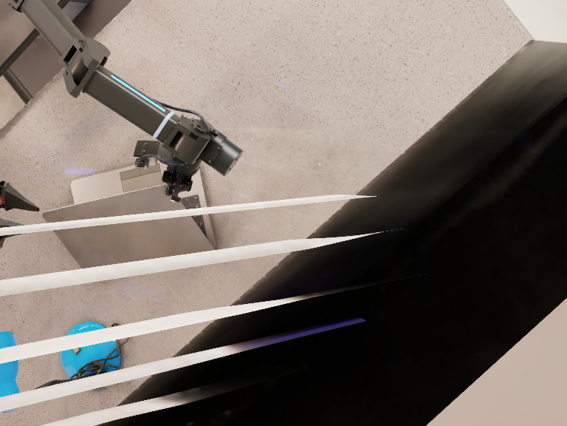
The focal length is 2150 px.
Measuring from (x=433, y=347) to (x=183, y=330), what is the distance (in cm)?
84.6

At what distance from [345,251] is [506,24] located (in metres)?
0.83

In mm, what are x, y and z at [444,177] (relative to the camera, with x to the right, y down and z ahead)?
(358, -80, 4784)

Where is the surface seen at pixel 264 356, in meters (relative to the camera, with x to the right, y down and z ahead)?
(-0.046, 0.351, 5.271)

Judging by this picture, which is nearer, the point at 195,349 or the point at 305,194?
the point at 305,194

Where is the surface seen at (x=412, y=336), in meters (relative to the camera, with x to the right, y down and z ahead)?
(0.306, 0.292, 5.120)

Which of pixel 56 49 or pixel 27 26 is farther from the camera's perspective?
pixel 27 26

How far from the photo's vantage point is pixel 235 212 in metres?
4.41

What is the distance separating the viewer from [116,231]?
4419mm

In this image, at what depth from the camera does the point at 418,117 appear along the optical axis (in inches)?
166.67

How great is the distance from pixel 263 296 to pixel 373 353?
1.986 feet

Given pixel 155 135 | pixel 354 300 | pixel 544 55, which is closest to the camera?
pixel 155 135

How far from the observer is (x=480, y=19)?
4171 mm

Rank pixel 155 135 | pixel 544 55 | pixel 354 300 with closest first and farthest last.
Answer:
pixel 155 135, pixel 544 55, pixel 354 300

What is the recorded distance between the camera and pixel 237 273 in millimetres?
4414

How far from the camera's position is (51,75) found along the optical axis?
17.049 feet

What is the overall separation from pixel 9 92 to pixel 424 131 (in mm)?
1657

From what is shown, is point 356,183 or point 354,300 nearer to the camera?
point 356,183

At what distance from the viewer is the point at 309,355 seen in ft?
17.17

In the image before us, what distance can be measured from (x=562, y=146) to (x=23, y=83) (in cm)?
131.1

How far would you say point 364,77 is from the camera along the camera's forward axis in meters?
4.28

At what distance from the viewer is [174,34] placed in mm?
4449

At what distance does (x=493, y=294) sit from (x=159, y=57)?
1.07 metres
